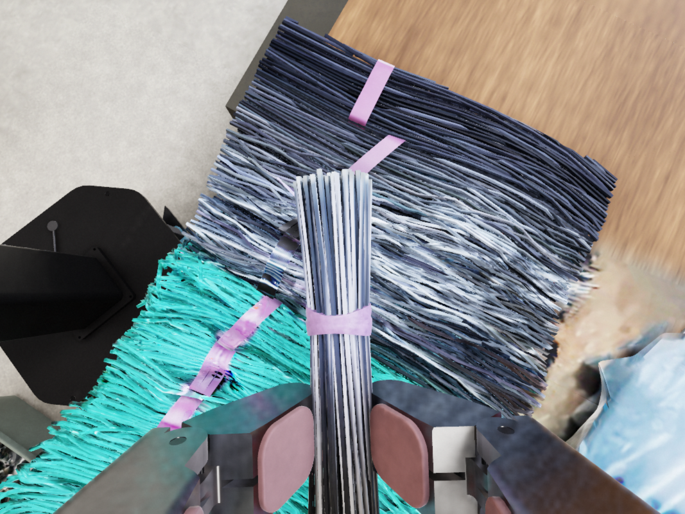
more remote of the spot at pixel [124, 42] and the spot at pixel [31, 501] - The spot at pixel [124, 42].
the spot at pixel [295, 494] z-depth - 212 millimeters.
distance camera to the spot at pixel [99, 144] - 1147 millimeters.
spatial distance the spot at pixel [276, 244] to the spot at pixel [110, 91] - 1387 millimeters.
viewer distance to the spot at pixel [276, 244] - 223 millimeters.
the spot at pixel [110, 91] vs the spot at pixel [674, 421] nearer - The spot at pixel [674, 421].
